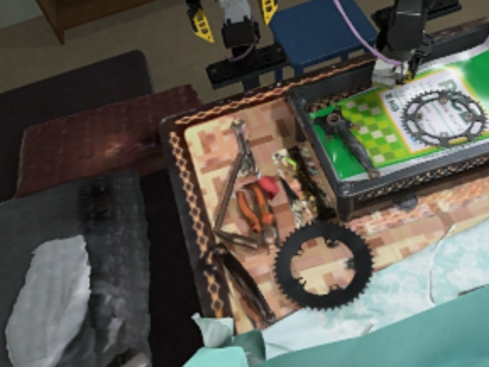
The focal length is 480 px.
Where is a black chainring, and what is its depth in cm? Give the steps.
Location: (329, 300)
Opposite edges: (282, 245), (366, 287)
Size in the image = sqrt((366 - 282)**2 + (287 - 245)**2) = 94 px
True size ~ 17.5 cm
Distance = focal length * true size / size in the image = 480 * 17.5 / 94 = 89.4 cm
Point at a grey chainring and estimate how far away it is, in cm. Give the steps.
Location: (469, 139)
Opposite edges: (401, 120), (485, 120)
Size in the image = 485 - 401 = 84 px
True size ~ 16.6 cm
Distance = focal length * true size / size in the image = 480 * 16.6 / 84 = 94.9 cm
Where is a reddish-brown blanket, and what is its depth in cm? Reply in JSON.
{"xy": [60, 149], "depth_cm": 140.8}
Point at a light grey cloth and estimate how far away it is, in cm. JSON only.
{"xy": [56, 268], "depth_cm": 112.5}
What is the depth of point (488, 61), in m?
1.060
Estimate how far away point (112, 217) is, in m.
1.252
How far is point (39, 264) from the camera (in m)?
1.142
